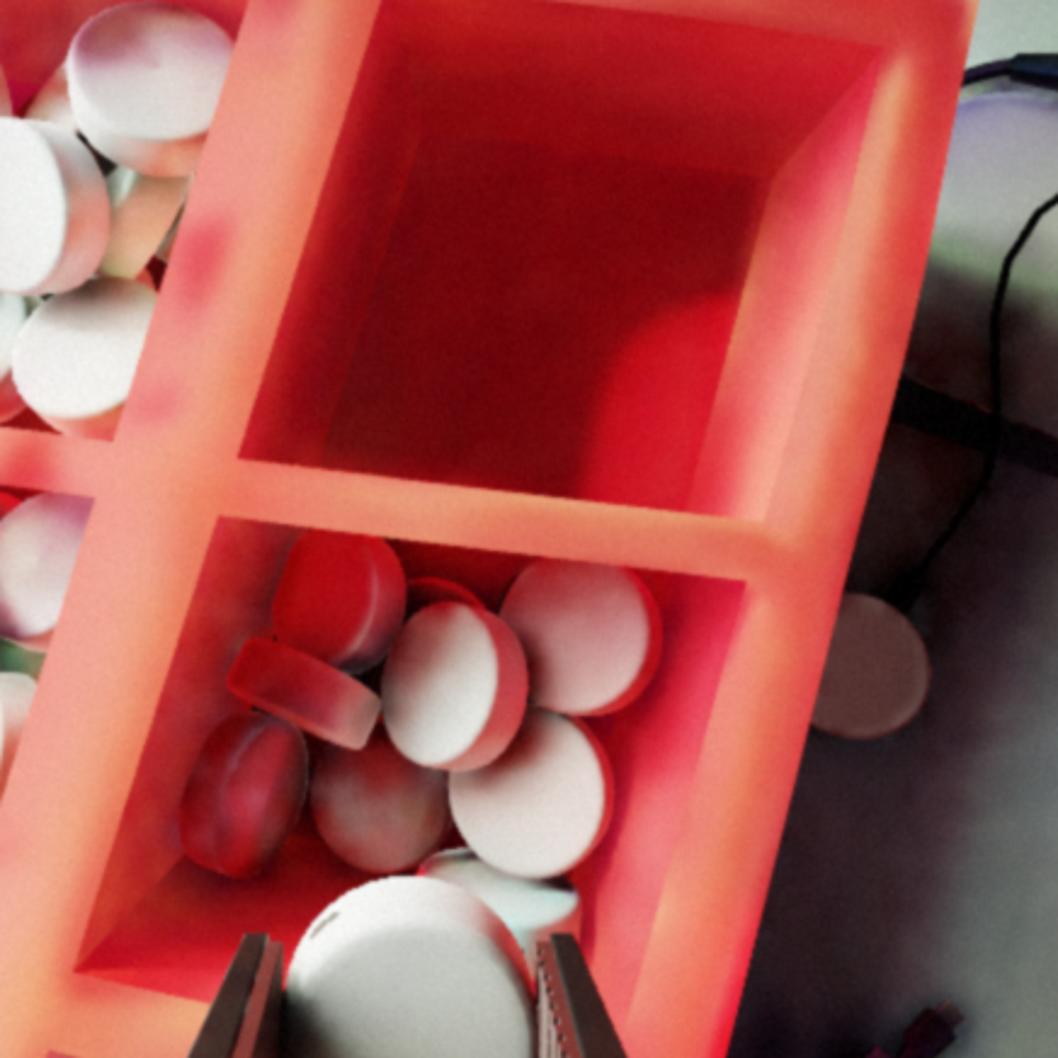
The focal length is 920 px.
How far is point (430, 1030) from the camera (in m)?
0.168
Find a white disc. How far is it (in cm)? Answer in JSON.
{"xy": [399, 986], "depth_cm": 16.8}
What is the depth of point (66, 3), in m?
0.273
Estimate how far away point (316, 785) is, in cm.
31.0
